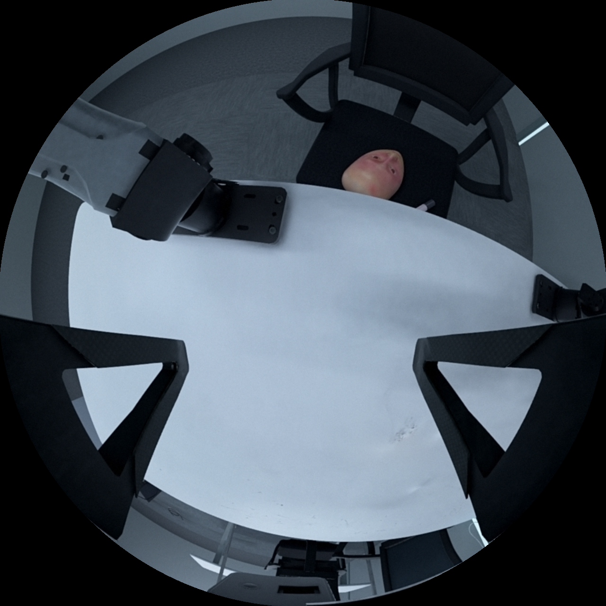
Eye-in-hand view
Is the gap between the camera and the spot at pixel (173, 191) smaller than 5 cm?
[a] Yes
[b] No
b
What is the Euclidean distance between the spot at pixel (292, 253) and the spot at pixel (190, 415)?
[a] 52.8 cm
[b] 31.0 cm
b
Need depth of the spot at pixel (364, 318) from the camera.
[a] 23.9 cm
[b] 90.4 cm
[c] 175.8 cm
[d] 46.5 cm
a
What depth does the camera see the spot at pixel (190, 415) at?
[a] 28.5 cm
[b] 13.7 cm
a
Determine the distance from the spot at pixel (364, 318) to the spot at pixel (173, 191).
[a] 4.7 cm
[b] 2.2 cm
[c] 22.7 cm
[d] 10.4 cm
c
